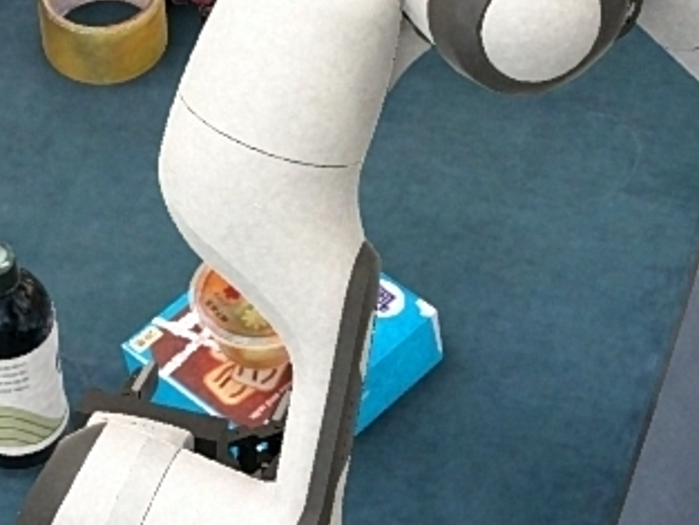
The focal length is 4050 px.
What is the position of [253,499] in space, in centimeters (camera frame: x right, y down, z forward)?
(-5.5, 13.5, 230.9)

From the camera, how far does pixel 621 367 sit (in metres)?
2.739

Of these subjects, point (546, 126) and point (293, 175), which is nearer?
point (293, 175)

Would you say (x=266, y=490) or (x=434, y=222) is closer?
(x=266, y=490)

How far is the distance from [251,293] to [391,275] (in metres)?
0.559

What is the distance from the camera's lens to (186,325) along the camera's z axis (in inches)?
106.60

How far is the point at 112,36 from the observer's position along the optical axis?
9.438 ft

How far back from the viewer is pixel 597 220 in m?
2.822

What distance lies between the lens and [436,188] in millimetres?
2844

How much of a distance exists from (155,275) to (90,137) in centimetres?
13.8

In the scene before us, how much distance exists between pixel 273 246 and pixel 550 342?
565 mm

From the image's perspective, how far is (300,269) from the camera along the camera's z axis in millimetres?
2229

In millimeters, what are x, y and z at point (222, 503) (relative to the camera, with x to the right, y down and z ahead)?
(-72, 137, 2302)

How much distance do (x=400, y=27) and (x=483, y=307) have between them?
578 mm

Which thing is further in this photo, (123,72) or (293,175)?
(123,72)

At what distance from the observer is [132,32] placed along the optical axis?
2.882 meters

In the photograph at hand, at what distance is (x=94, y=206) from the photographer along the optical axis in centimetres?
284.2

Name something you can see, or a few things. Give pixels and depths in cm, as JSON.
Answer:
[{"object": "dark bottle", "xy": [3, 347], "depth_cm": 259.3}, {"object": "yellow tape roll", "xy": [92, 56], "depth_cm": 289.2}]
